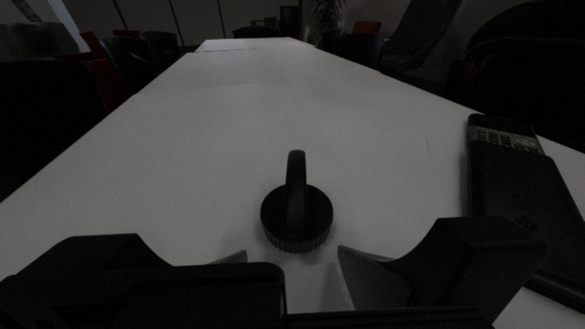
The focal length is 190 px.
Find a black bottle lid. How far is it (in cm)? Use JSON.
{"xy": [302, 219], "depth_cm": 12.5}
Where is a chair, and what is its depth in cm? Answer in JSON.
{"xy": [123, 56], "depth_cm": 110.8}
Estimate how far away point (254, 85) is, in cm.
56.6
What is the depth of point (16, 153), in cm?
43.9
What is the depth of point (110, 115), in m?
0.415
